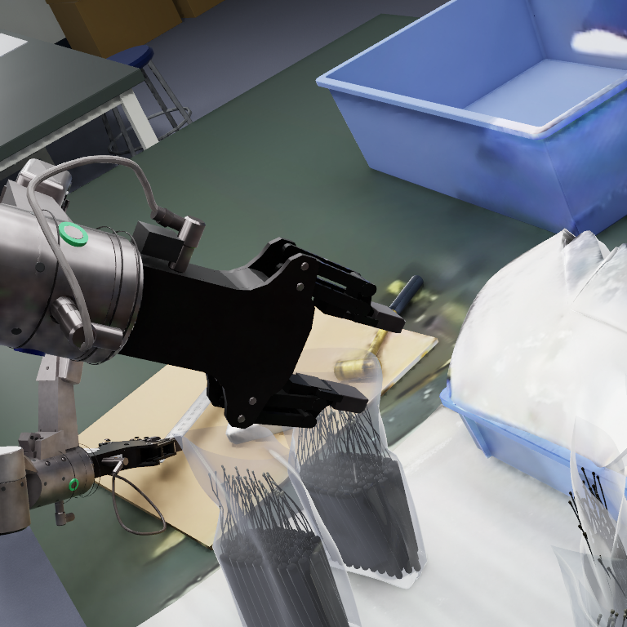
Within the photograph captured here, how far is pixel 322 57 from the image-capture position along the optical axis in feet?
8.96

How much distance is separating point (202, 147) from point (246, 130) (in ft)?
0.33

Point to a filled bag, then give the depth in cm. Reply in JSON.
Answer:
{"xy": [260, 501], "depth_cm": 103.9}

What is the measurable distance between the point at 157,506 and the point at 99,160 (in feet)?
3.20

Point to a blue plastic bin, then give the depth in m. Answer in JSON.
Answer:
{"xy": [543, 453], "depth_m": 1.112}

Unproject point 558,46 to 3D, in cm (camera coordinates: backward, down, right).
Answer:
(-210.1, -45.8, 42.0)

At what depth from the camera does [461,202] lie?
5.926 ft

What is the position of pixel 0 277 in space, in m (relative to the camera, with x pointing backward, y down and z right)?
(-0.477, -0.014, -0.122)

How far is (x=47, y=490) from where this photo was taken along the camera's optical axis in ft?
4.26

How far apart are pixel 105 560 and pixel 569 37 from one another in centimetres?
120.3

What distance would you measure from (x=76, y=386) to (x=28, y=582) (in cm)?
119.9

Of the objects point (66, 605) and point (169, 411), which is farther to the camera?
point (66, 605)

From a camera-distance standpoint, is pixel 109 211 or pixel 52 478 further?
pixel 109 211

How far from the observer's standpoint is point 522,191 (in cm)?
161.4

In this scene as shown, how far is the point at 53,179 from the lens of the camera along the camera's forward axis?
0.61 metres

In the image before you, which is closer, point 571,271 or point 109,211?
point 571,271

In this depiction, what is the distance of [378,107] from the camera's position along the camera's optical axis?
186.2 centimetres

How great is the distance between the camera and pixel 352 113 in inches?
77.64

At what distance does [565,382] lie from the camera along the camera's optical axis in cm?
114.6
